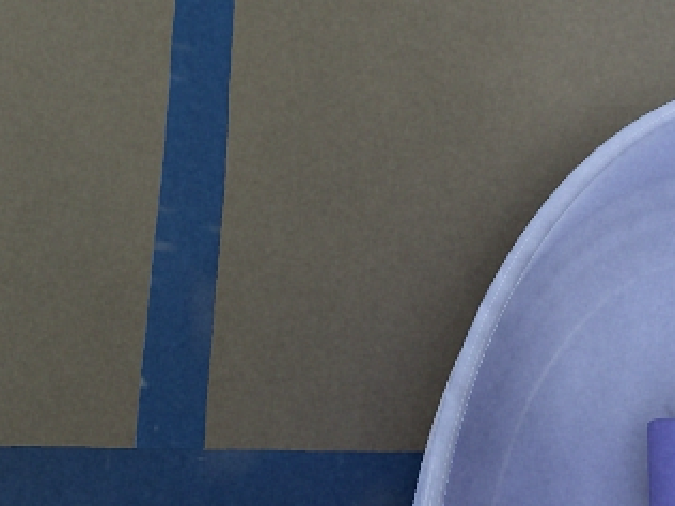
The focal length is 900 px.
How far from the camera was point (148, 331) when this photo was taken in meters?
0.145

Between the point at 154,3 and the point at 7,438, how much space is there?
75 millimetres

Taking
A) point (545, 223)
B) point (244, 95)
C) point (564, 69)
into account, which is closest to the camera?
point (545, 223)

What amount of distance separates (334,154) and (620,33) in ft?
0.267

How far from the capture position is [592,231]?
17.1cm

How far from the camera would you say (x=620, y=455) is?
170 millimetres

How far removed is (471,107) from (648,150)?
0.122 ft

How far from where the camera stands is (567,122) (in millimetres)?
190

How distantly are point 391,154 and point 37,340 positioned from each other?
7.1 cm

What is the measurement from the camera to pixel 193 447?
144 mm

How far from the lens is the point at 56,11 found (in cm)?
15.0

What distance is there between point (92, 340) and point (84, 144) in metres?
0.031

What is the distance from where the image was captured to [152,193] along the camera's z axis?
15.0 centimetres

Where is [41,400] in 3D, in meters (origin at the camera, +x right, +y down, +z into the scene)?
(-0.043, 0.022, 0.137)

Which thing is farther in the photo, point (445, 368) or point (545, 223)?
point (445, 368)

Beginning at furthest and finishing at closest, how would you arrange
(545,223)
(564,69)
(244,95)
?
(564,69), (244,95), (545,223)

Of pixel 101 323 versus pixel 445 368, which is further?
pixel 445 368

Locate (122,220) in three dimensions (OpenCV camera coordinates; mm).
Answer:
(-34, -5, 147)

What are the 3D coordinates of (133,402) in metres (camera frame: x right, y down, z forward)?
(-0.031, 0.023, 0.142)

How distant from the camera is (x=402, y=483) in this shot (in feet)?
0.514

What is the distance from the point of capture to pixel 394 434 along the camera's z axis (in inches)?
6.23

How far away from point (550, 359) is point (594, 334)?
0.041 ft

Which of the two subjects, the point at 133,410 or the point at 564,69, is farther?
the point at 564,69
